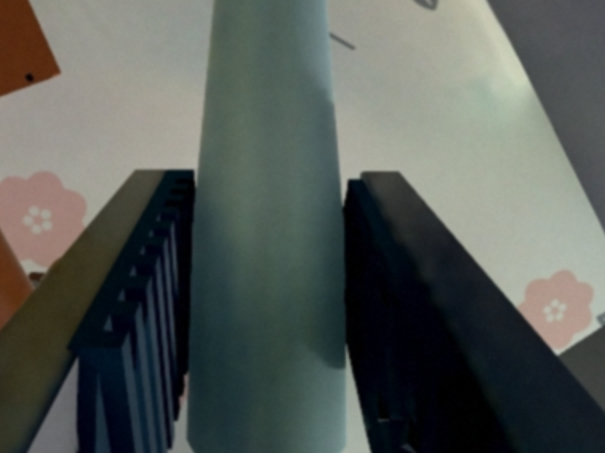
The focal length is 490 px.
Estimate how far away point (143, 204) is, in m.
0.06
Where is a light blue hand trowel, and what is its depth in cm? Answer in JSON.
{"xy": [276, 437], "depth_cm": 5.8}
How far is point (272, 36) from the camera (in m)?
0.07
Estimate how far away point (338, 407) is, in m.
0.06
